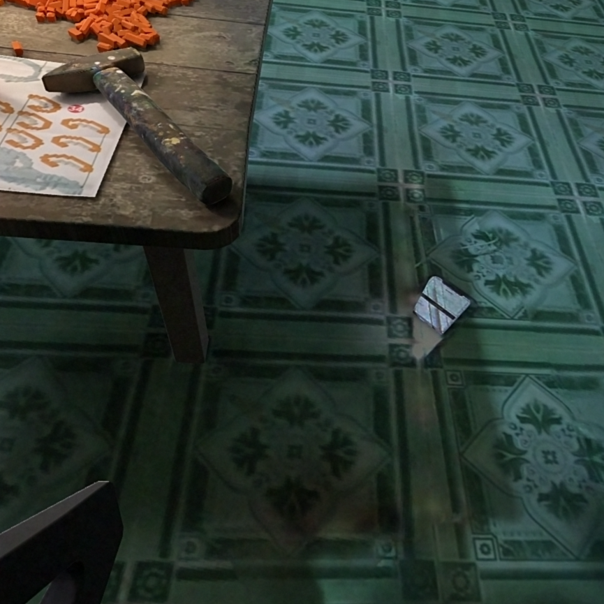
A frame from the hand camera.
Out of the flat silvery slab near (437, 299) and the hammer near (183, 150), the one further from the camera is the flat silvery slab.
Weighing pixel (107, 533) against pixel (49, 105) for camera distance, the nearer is pixel (107, 533).
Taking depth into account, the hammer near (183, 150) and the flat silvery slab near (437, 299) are 48.7 cm apart.
